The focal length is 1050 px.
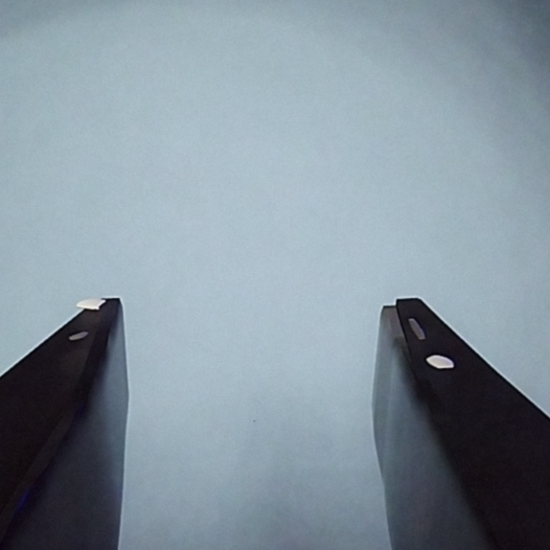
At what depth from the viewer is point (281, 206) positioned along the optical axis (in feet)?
0.577

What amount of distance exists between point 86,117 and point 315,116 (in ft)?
0.165

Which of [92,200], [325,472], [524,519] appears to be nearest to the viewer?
[524,519]

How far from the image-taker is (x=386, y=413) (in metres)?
0.083

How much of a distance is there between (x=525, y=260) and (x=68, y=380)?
97 mm

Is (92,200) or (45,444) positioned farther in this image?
(92,200)

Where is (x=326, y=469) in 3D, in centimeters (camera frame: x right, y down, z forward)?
(0.8, 3.0, 16.3)

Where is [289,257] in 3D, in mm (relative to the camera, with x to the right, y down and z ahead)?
(2, -3, 173)

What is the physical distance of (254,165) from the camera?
18.0 centimetres

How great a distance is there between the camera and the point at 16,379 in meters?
0.071

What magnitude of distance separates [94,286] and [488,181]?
0.076 m

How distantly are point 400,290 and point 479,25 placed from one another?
0.042 m

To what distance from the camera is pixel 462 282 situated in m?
0.158

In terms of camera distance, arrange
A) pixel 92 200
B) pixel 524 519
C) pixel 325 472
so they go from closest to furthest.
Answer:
pixel 524 519 → pixel 325 472 → pixel 92 200

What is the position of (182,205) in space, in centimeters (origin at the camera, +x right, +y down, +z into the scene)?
(-1.6, -1.2, 18.6)

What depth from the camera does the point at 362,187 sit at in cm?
16.9

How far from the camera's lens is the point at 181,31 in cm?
19.3

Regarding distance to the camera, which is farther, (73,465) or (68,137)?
(68,137)

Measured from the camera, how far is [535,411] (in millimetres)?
68

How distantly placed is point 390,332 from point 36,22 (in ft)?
0.493

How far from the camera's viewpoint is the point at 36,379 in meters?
0.071
